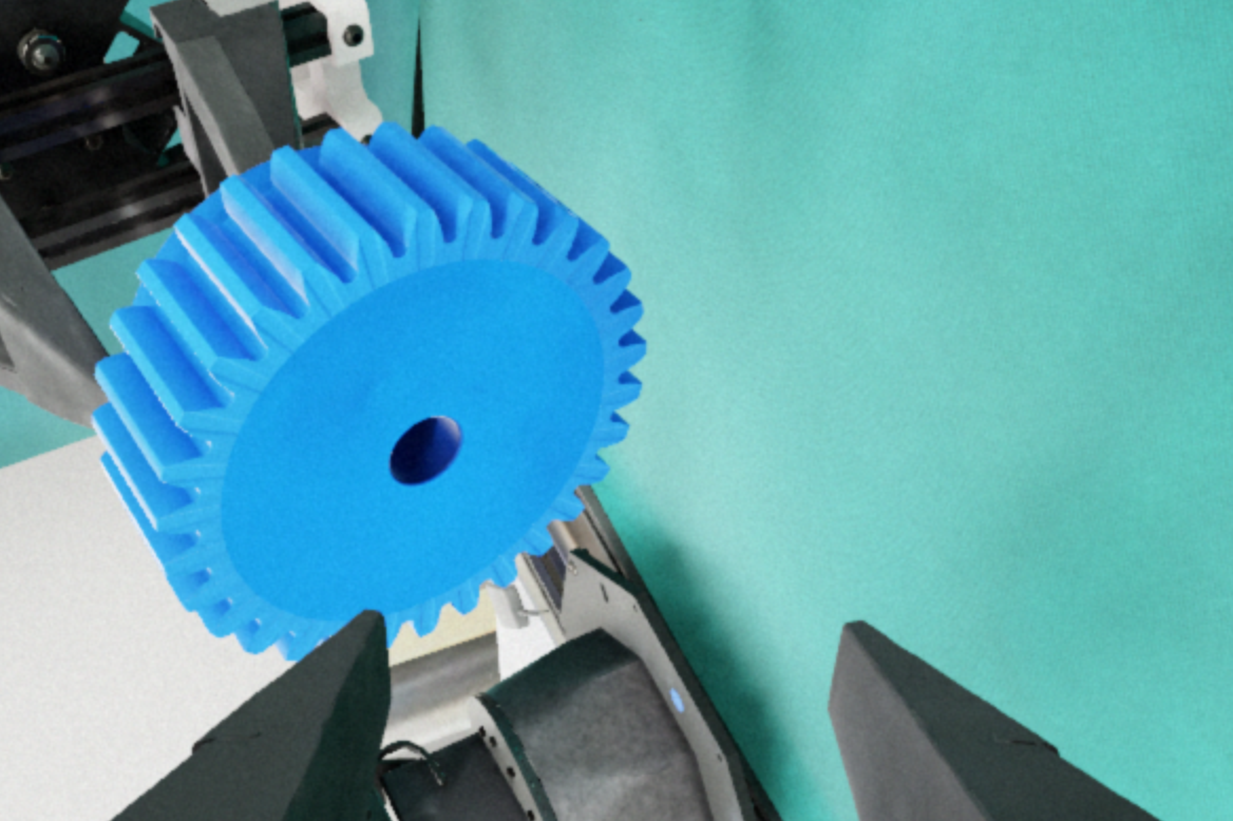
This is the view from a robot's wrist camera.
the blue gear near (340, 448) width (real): 0.089 m
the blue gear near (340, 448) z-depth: 0.223 m
